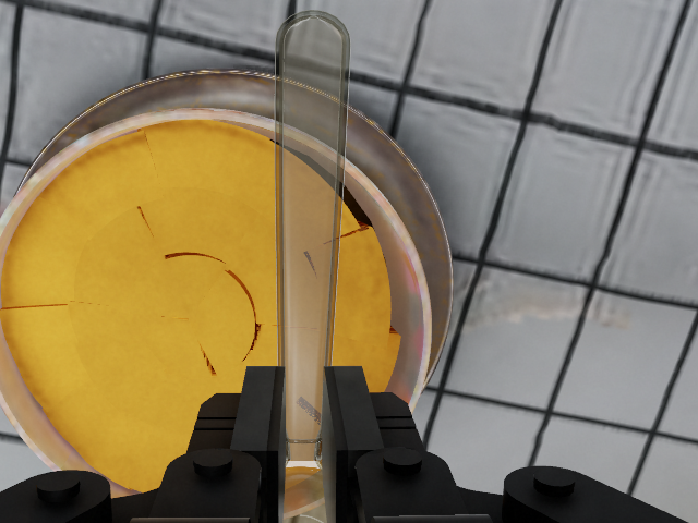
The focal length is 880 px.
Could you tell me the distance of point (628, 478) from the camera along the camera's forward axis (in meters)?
0.315

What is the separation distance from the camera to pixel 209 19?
0.846 ft

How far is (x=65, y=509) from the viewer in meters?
0.101

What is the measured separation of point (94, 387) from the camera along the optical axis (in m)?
0.242

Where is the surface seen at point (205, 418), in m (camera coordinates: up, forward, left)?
(-0.025, 0.140, 0.023)

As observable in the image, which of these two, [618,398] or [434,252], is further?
[618,398]

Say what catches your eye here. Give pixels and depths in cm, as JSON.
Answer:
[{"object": "bowl", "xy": [0, 356], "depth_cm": 23.1}]

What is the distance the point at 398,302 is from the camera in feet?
0.815

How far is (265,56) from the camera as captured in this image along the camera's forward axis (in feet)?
0.861

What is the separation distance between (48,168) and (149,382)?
0.067 m

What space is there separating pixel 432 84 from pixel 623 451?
0.146 metres

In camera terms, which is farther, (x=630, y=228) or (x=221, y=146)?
(x=630, y=228)

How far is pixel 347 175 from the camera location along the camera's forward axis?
233 millimetres

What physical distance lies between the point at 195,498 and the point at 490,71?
0.194m

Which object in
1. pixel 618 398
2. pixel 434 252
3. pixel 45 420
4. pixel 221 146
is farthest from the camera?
pixel 618 398

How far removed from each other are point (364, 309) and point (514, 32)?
0.098m

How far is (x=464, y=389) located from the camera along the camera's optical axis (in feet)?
0.986

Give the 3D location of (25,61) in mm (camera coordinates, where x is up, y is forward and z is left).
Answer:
(59, 259, 95)
